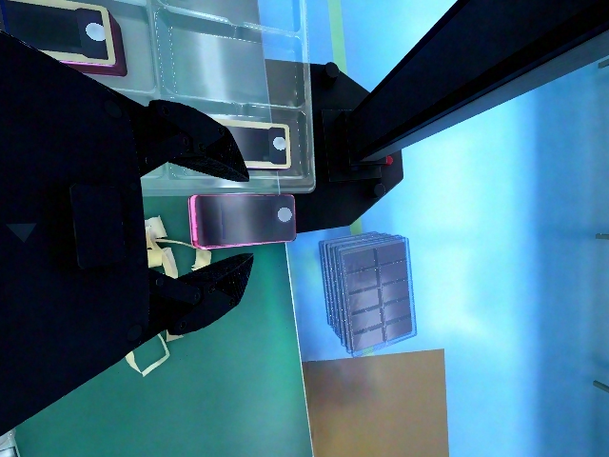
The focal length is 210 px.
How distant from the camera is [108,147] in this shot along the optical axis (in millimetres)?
67

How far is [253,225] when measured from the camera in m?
0.23

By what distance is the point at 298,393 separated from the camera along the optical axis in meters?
0.30

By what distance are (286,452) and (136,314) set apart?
0.37 metres

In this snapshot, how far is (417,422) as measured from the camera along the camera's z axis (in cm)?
128.7

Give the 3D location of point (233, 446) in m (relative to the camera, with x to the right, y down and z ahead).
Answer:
(-0.086, 0.281, 0.286)

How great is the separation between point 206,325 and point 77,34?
286 mm

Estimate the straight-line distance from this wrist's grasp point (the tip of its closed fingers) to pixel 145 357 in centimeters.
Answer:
20.7

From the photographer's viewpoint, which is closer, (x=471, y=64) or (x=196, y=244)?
(x=196, y=244)

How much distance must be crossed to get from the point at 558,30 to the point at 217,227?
40.7cm

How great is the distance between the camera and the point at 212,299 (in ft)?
0.43

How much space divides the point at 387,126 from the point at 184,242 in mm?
476

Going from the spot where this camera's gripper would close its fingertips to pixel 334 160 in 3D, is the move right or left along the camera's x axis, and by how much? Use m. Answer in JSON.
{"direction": "right", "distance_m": 0.166}

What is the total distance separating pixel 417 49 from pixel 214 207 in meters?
0.46

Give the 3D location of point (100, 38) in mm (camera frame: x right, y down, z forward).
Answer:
(-184, -175, 218)

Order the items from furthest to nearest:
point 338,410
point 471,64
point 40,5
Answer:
1. point 338,410
2. point 471,64
3. point 40,5

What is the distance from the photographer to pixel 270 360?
0.29m

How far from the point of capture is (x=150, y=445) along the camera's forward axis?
26.6cm

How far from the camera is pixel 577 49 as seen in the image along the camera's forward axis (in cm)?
19.5

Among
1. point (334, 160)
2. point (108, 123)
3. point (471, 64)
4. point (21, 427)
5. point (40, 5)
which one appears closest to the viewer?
point (108, 123)

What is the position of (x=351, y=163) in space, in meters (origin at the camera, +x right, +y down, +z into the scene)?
(0.163, -0.210, 0.668)

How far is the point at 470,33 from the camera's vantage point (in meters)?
0.28

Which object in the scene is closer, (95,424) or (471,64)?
(95,424)

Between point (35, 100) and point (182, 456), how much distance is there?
385mm

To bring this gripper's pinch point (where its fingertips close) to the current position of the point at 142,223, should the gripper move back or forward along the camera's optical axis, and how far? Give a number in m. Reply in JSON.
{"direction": "back", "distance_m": 0.129}

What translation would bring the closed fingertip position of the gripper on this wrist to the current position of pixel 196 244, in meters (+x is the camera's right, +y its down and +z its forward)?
(-0.054, 0.025, 0.015)

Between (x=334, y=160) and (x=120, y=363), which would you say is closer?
(x=120, y=363)
